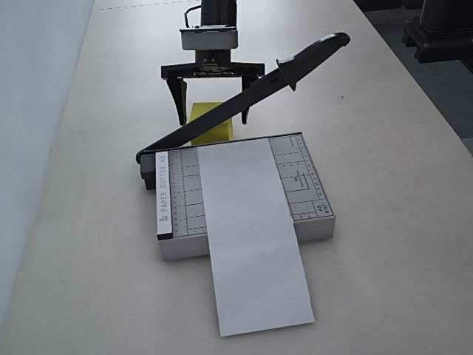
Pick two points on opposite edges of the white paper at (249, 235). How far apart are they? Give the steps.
Real span ≈ 10.4 cm
Endpoints: (208, 241), (293, 229)
Span in the image = √((293 - 208)² + (241 - 229)²) = 86 px
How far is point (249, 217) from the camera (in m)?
0.619
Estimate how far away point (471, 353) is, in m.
0.512
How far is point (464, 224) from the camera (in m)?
0.647
